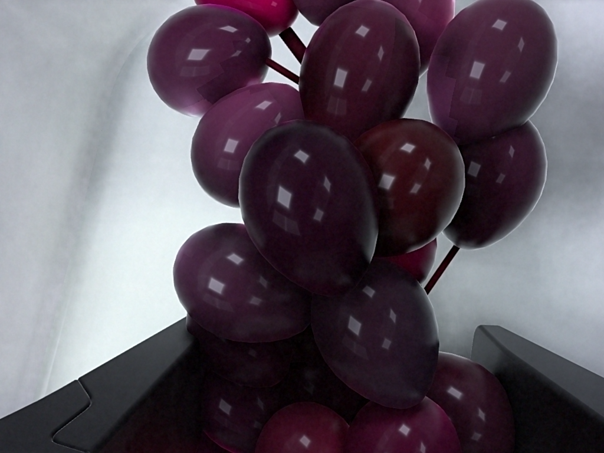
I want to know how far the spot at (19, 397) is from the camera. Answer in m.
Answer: 0.175
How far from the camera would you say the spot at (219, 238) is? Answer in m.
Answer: 0.081
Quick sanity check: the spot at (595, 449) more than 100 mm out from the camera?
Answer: No.
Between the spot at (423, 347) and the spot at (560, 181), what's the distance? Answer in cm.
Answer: 7.5
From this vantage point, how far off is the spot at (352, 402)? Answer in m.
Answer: 0.095
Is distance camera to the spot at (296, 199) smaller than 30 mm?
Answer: No.
